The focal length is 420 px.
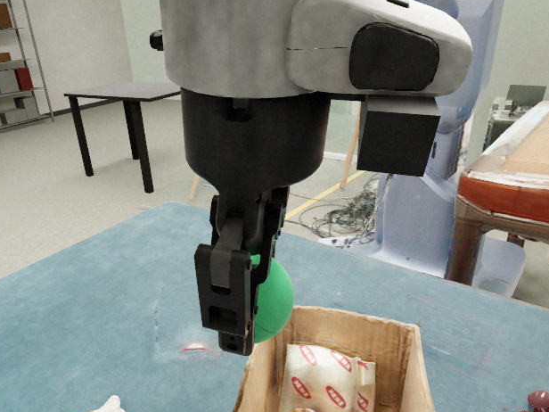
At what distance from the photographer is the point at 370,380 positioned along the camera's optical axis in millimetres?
394

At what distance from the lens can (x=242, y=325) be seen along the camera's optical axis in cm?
21.5

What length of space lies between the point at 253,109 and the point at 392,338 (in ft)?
0.965

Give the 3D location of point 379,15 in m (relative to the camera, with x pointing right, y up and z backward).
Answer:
(0.034, 0.067, -0.162)

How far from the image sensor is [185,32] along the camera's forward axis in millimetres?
168

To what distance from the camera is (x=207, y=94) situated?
0.177m

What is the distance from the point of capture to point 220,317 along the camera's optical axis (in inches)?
8.72

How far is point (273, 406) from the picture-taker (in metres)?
0.425

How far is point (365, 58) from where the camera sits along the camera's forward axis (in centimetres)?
16.9

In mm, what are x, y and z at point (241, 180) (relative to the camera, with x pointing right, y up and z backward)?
(-18, 11, -201)

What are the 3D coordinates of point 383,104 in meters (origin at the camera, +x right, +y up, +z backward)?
(0.039, 0.038, -0.174)

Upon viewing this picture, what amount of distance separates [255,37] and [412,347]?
31.9 cm

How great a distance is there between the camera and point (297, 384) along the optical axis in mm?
395

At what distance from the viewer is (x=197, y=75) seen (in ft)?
0.571
